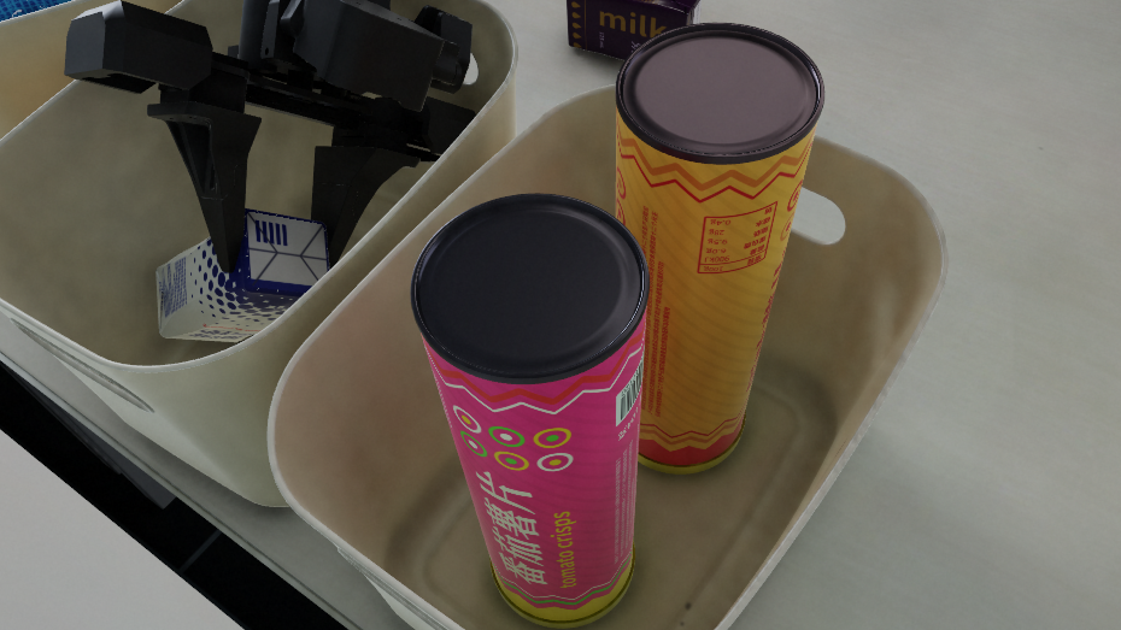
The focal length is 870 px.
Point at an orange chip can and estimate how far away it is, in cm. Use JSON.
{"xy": [712, 216], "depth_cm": 28.6}
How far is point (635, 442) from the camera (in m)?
0.299
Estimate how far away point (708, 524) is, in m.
0.426
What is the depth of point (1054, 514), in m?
0.423
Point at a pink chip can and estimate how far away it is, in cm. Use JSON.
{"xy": [549, 436], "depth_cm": 25.2}
